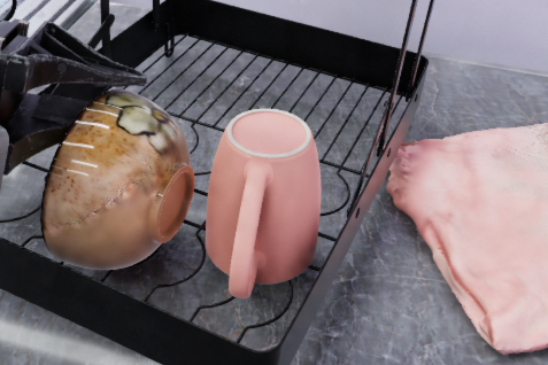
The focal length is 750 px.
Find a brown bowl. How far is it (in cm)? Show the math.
Location: (126, 187)
Edge pixels: (92, 269), (148, 99)
Span in the image = √((148 - 92)² + (269 - 99)²) = 179 px
True span ≈ 12.1 cm
Distance = focal length × true span / span in the image = 750 × 12.1 / 179 = 50.7 cm
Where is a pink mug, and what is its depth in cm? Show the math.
Location: (268, 173)
Edge pixels: (263, 109), (263, 284)
Span in the image = 284 - 109 = 175 px
True span ≈ 12.3 cm
Distance = focal length × true span / span in the image = 750 × 12.3 / 175 = 52.7 cm
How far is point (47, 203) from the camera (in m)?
0.49
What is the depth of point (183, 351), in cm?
45.7
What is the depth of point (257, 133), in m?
0.51
